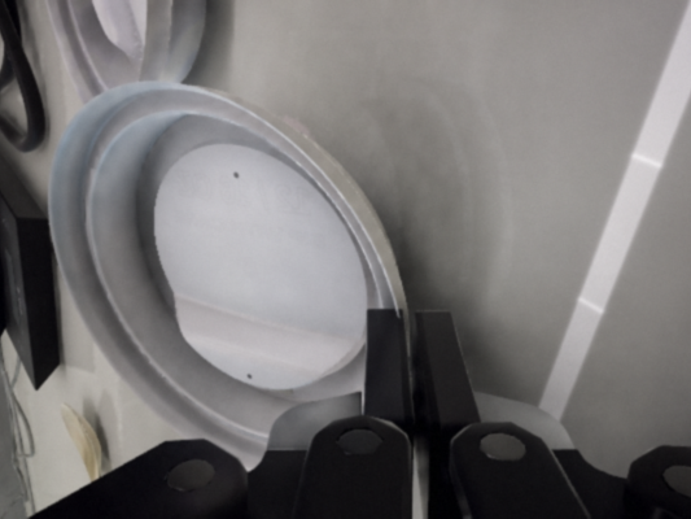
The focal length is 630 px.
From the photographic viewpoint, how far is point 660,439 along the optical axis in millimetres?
92

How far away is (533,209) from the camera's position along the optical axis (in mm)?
101

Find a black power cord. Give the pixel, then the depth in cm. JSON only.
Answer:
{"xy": [18, 68], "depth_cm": 29.5}

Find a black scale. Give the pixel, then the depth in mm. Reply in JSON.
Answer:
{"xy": [11, 222], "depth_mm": 335}

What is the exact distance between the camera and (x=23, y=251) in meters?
0.336

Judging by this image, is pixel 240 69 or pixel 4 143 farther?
pixel 4 143

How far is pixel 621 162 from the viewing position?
8.8cm

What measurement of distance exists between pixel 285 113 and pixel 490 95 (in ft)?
0.201

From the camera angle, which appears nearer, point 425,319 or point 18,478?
point 425,319

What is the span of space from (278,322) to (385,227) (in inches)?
1.45

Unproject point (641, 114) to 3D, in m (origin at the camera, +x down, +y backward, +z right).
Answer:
(-0.020, -0.085, 0.041)

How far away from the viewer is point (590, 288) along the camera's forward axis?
9.6 cm

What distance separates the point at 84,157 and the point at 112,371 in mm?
193

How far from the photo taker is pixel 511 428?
75 mm

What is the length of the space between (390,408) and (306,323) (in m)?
0.063

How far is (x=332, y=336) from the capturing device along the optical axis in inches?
5.58

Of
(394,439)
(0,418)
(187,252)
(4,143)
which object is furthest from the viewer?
(0,418)

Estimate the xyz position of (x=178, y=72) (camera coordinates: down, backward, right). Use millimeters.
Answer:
(-53, -180, -48)

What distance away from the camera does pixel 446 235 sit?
0.118 m
